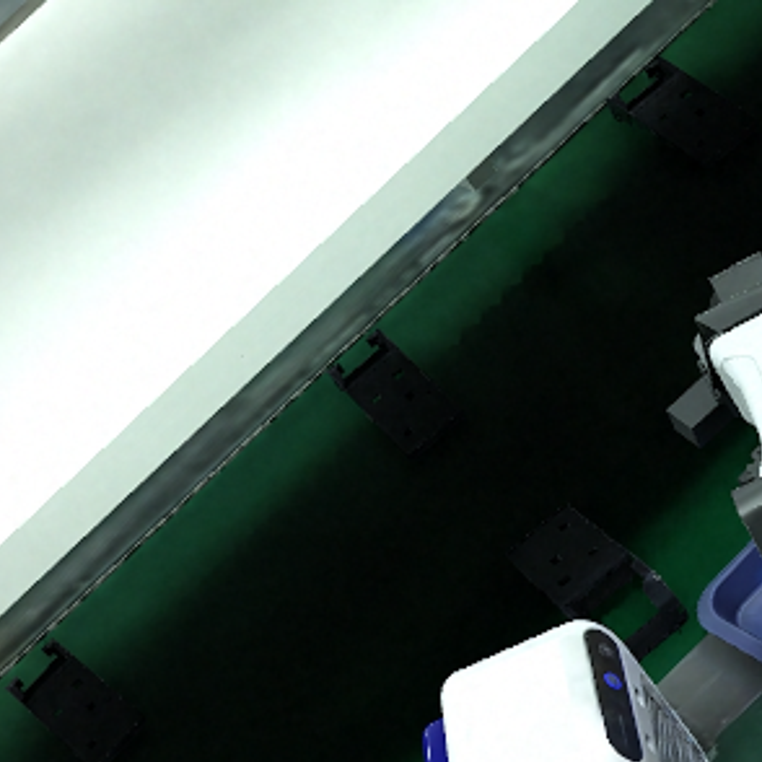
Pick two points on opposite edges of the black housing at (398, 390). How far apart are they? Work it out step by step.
Real size ≈ 7.7 cm
Edge pixels: (370, 419), (419, 370)
Size in pixels = √((419 - 370)² + (419 - 370)²) = 69 px
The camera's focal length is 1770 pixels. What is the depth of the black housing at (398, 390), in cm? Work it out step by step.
Distance from the camera = focal length · real size / size in pixels = 1770 · 7.7 / 69 = 197.5 cm
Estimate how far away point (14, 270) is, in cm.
141.0
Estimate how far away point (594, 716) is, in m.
1.16
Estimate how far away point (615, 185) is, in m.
2.02
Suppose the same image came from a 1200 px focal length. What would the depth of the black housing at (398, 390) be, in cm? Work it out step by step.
Distance from the camera = focal length · real size / size in pixels = 1200 · 7.7 / 69 = 133.9 cm
